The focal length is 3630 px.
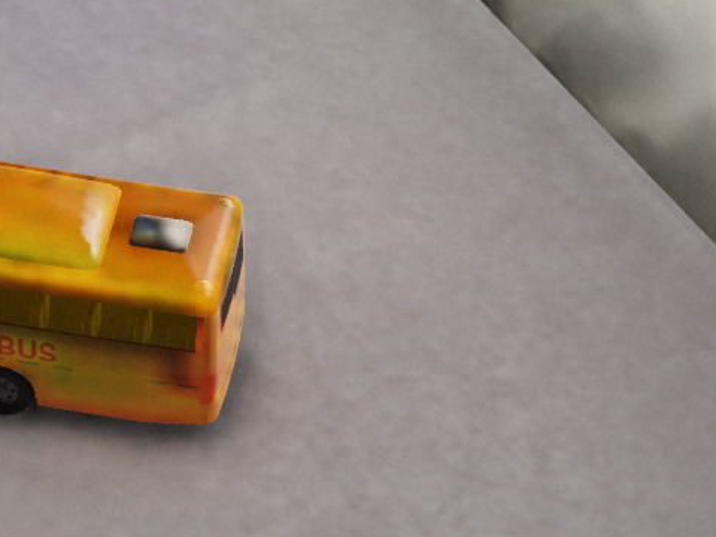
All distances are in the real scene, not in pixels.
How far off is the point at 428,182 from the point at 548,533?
13.6 cm

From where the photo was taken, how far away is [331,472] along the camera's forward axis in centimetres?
99.0

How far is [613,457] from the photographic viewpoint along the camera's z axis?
999mm

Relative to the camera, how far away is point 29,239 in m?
0.96

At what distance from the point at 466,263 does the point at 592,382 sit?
56mm

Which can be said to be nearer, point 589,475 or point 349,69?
point 589,475

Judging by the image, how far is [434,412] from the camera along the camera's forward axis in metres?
1.01

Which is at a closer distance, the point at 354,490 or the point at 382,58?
the point at 354,490

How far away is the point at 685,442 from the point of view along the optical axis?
3.296 ft

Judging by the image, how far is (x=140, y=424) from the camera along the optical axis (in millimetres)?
998

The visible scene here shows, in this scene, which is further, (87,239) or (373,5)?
(373,5)

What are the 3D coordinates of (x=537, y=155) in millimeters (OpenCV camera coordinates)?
(54, -34, 1080)

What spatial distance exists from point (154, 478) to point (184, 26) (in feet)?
0.60

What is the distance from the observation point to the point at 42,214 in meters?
0.97

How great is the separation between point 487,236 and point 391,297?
0.04m

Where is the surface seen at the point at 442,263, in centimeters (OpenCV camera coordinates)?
(2.4, -0.2, 104.7)

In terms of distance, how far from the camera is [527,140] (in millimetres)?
1084

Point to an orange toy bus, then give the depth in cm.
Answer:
(67, 257), 96.0 cm
